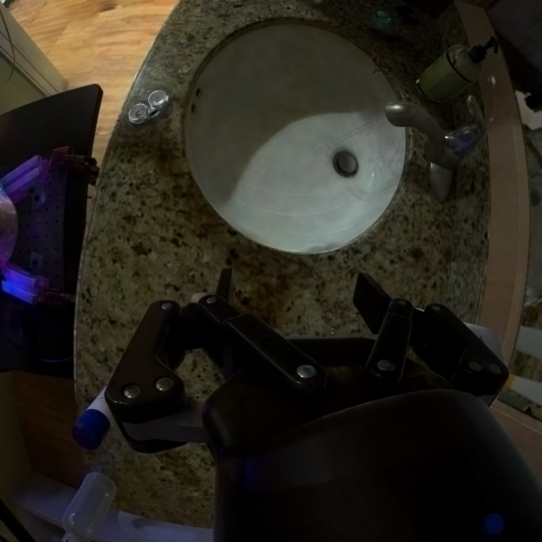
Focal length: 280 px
Operator: Report the horizontal and vertical correction that brings the gripper in line with the silver faucet near (439, 186). A rough figure will do. Say it as you would aloud.
Robot: right by twenty-seven centimetres, then up by five centimetres
Operator: How far apart sideways are the gripper tips and the tap handle near (466, 138), and in what direction? A rough figure will do. Say it as you would aloud.
Robot: right by twenty-seven centimetres
Operator: closer to the fingers: the point at (79, 353) or the soap dispenser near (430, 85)
Robot: the point at (79, 353)
Operator: Estimate the vertical offset, in the gripper frame, from the end-effector axis to the tap handle near (466, 138). A rough figure will do. Say it as you would aloud.
Robot: up by thirteen centimetres
Operator: How far are the gripper fingertips from the point at (337, 268)? A rough figure will do. Say it as you would aloud.
Robot: twenty centimetres
Operator: Determine whether the point at (141, 243) is within 10 centimetres of the end-effector fingertips. Answer yes or no.
Robot: no
